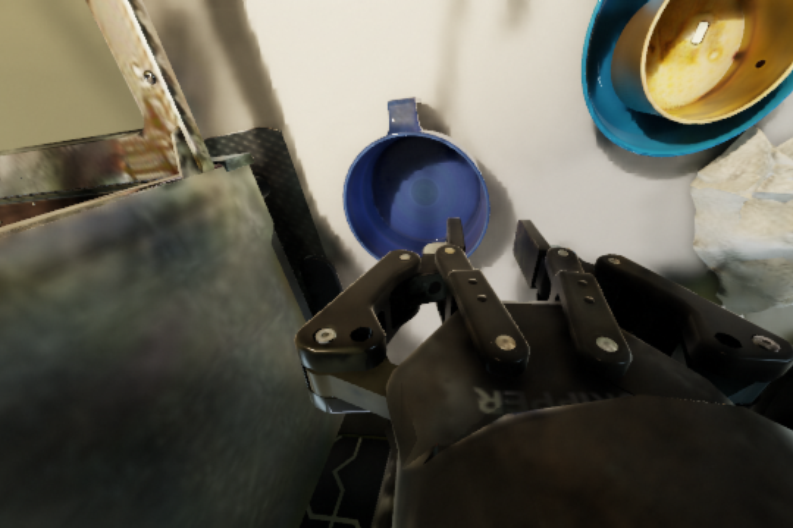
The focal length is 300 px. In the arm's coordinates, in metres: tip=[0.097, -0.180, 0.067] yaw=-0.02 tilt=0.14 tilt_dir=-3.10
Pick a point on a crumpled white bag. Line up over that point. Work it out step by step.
Crumpled white bag: pixel (752, 209)
Where the gripper would land: (485, 201)
Error right in the picture ≈ 0.185 m
Error up in the picture ≈ 0.004 m
Picture right, in the arm's axes = (cos(yaw), sin(yaw)) = (cos(-0.02), sin(-0.02)) = (1.000, -0.020)
Picture up, in the arm's axes = (-sin(yaw), cos(yaw)) = (0.020, 1.000)
Move = error right × picture right + error up × picture up = 0.185 × (1.000, -0.020) + 0.004 × (0.020, 1.000) = (0.185, 0.000) m
Target = tip + move = (0.097, -0.180) + (0.185, 0.000) = (0.282, -0.180) m
Distance to move = √(0.185² + 0.000²) = 0.185 m
Lined up before moving (within 0.02 m)? 0.185 ≥ 0.02, so no
